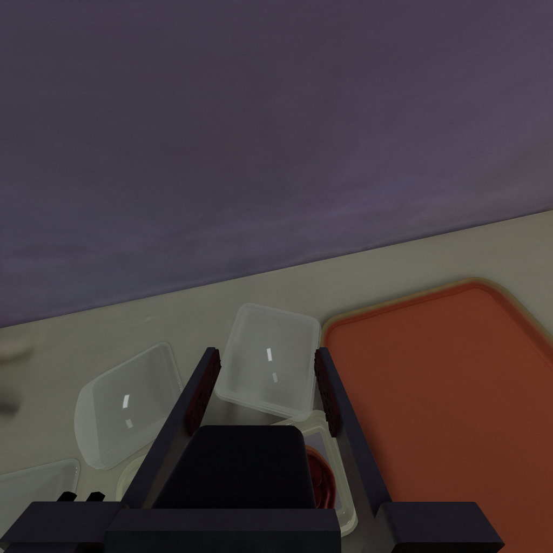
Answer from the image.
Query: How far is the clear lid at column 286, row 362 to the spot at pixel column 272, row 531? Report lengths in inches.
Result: About 3.3 in, straight-line.
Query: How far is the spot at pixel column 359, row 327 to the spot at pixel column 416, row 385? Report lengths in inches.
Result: About 2.5 in, straight-line.
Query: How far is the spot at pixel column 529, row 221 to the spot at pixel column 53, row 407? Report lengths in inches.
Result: About 23.5 in, straight-line.
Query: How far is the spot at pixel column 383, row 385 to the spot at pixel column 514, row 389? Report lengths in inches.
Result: About 4.5 in, straight-line.
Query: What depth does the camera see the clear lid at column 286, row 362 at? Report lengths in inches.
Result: It's 4.0 in away.
